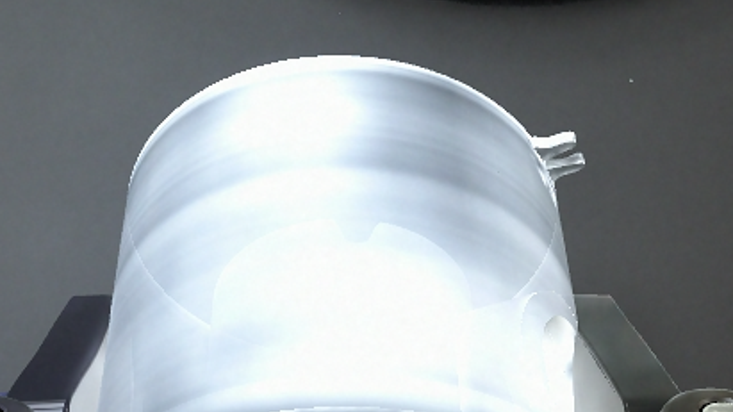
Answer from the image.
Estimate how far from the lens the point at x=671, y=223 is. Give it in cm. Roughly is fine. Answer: 25 centimetres
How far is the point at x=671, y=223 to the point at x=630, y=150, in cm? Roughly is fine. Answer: 2 centimetres
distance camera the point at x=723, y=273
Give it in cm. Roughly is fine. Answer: 25 centimetres
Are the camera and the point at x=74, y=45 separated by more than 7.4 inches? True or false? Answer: True
